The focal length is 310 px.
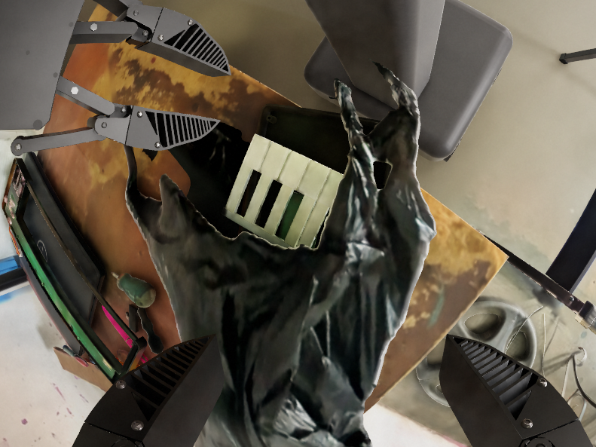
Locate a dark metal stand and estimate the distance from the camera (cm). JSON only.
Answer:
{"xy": [594, 228], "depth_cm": 47.8}

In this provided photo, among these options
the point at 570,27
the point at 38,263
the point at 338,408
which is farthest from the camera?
the point at 570,27

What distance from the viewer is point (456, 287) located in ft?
0.844

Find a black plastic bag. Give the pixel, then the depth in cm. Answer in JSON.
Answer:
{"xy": [291, 408], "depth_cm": 22.8}

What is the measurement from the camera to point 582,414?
1.930ft

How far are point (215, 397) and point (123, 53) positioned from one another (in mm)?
460

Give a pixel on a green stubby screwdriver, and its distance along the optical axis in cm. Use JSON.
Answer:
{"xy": [141, 296], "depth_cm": 35.0}

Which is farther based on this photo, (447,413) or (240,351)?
(447,413)

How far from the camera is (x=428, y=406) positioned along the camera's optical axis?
1028 millimetres

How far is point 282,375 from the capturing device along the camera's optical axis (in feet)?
0.750

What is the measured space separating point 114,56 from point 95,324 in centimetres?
43.7

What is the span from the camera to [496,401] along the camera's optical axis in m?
0.070

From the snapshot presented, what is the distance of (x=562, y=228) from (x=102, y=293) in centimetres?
127.2

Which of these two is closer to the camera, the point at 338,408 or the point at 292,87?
the point at 338,408

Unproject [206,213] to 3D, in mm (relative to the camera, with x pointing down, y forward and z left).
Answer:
(-10, 334, 100)

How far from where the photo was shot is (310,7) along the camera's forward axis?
0.370 metres

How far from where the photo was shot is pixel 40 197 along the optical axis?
43.9 cm

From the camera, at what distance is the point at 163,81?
0.338 meters

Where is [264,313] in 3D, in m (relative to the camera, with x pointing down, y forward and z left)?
(0.069, 0.232, 0.027)

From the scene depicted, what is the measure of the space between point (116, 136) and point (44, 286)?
1.597ft
